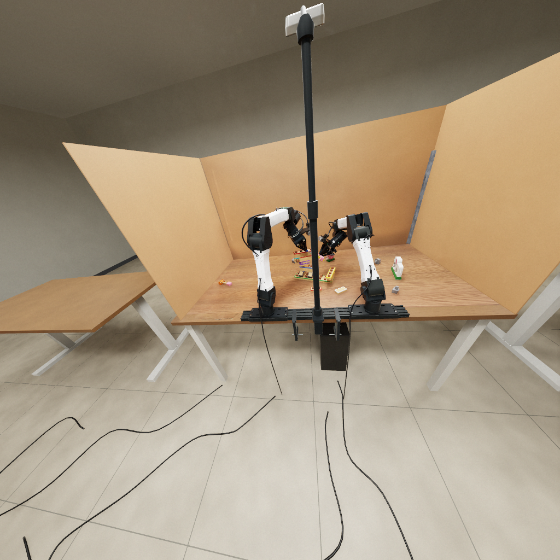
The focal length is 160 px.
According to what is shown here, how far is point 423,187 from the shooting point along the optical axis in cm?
110.6

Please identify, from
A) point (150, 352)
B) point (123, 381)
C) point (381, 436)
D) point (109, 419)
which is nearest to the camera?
point (381, 436)

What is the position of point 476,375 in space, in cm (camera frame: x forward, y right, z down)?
(112.8, 134.7, 66.0)

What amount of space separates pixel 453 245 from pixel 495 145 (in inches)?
17.40

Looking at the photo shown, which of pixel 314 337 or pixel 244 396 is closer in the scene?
pixel 244 396

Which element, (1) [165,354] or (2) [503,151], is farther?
(1) [165,354]

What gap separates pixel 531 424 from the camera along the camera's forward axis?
0.904 metres

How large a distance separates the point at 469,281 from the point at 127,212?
1647 mm

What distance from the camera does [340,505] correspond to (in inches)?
30.67

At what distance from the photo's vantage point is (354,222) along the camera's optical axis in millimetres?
753

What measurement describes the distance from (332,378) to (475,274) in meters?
1.057

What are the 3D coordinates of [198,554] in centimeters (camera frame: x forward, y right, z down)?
(72.7, -36.0, 121.7)

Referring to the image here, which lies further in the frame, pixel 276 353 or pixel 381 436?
pixel 276 353

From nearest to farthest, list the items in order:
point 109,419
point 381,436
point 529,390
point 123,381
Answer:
point 381,436, point 529,390, point 109,419, point 123,381

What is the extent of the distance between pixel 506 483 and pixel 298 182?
192.5 cm

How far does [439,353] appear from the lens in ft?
4.221

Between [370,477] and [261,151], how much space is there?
6.493ft

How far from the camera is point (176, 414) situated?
1.202m

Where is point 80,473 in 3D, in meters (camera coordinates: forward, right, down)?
(1.012, -1.233, 1.192)

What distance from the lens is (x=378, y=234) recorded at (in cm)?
130.9

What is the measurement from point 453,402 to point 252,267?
5.325 feet

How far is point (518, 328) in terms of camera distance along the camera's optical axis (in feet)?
3.843

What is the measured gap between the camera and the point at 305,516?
76.7 centimetres
